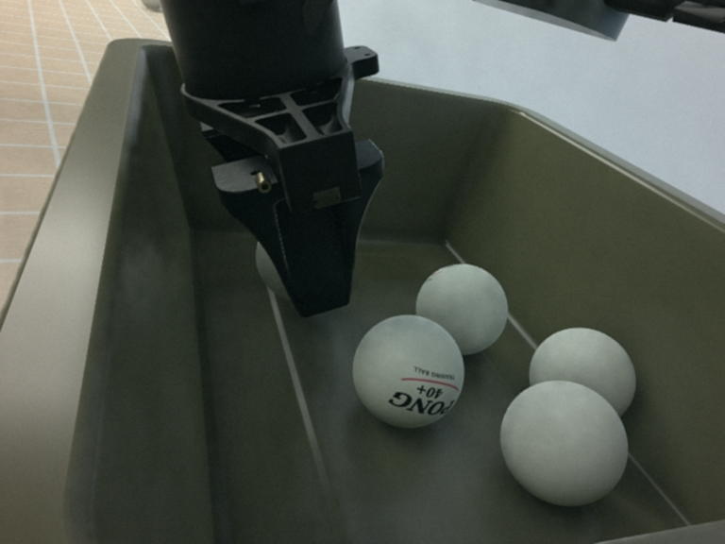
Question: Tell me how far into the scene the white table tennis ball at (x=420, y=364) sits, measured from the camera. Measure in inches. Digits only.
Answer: 7.1

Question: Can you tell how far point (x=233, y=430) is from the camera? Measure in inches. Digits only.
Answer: 7.4

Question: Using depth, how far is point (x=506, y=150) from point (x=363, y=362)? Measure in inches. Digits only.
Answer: 7.9

